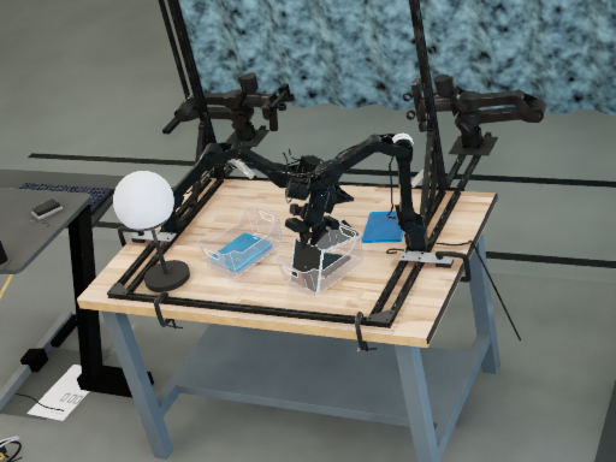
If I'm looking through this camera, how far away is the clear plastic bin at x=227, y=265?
12.4 ft

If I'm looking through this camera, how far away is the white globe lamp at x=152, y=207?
11.9 ft

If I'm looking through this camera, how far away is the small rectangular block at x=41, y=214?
13.7 ft

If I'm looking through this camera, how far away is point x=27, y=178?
15.6 ft

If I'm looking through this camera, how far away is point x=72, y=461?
14.3 ft

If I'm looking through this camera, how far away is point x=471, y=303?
15.4 ft

